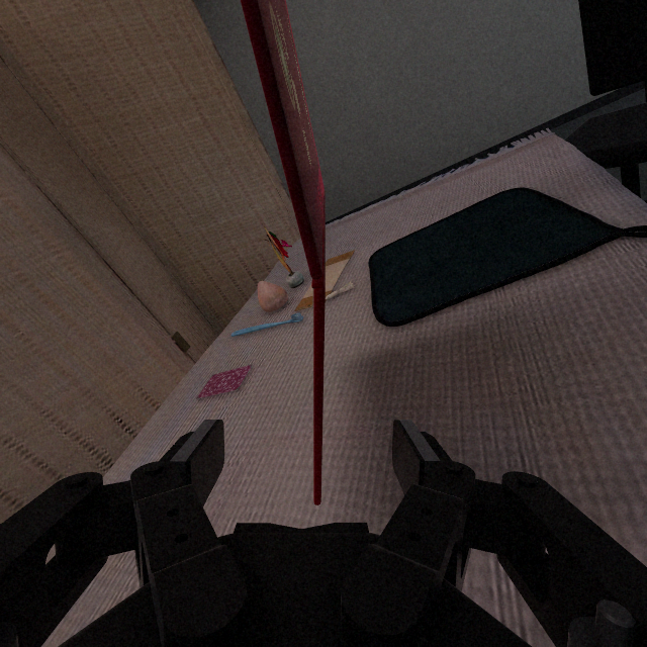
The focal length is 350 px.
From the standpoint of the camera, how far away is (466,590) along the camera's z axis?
0.672ft

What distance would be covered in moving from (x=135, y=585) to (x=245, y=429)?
7.04 inches

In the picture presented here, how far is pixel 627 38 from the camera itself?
127.3 cm

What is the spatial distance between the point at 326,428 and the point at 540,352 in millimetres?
220

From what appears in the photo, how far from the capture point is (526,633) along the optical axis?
17.9 centimetres

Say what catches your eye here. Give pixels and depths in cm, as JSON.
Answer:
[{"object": "pink patterned card", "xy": [226, 378], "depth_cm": 57.7}, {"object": "red certificate booklet", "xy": [291, 159], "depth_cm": 12.1}, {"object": "pink egg-shaped sponge", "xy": [269, 299], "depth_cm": 70.8}]

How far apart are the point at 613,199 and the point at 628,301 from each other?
0.223m

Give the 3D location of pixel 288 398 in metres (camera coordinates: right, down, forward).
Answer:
(-0.045, 0.098, 0.450)

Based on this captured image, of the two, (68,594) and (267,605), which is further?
(68,594)

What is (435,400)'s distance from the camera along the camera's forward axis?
0.330m

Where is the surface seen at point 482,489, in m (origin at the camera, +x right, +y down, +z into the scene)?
(0.047, 0.049, 0.101)

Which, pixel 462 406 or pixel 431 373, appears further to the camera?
pixel 431 373

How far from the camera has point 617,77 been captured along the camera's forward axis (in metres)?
1.358

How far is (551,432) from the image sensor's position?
25.4 cm

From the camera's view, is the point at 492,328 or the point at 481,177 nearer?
the point at 492,328

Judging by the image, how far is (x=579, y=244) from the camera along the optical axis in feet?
1.324

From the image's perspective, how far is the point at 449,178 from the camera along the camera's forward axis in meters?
0.875

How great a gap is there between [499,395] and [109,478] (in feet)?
1.762
